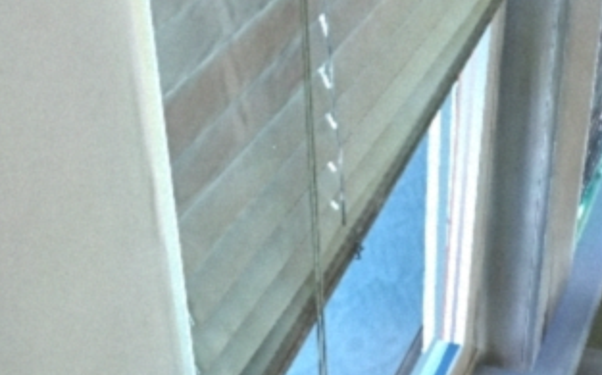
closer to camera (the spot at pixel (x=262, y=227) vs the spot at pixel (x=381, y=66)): the spot at pixel (x=262, y=227)
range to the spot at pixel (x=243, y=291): 13.6 inches
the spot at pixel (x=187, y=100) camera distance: 11.6 inches
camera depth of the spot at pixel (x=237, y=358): 13.7 inches
